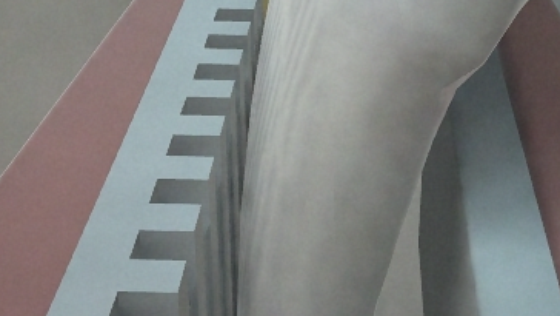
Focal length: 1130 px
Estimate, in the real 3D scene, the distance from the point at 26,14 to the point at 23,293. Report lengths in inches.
8.4

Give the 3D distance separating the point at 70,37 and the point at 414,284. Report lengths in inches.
6.4

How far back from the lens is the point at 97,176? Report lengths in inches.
1.8

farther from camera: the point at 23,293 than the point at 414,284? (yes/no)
no

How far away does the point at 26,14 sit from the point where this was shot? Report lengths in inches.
9.6

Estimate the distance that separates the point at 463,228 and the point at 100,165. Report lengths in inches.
0.6

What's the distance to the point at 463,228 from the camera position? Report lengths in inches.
1.7

